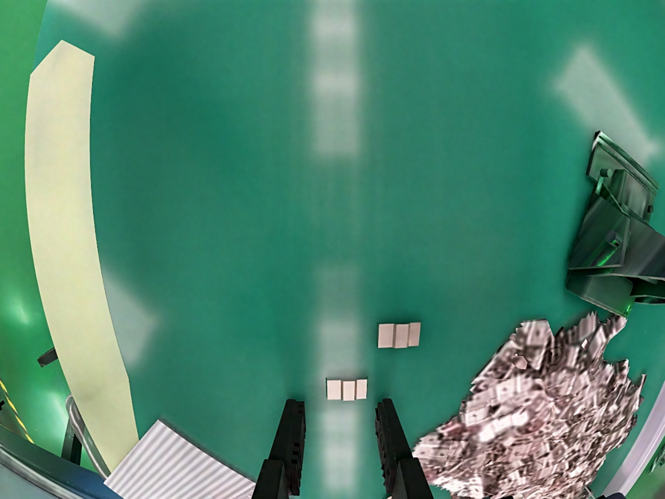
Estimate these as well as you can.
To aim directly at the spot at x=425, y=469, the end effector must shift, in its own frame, down.
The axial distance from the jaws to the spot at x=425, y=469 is 0.6 cm.
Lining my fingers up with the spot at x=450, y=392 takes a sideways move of 5.0 cm right.
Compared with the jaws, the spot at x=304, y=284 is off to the left.
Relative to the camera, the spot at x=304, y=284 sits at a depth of 11.8 cm.
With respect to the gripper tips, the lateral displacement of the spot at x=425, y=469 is 4.6 cm right.
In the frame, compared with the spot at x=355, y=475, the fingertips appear higher.
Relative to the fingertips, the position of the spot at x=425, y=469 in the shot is lower.
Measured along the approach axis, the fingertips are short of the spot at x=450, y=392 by 0.8 cm.
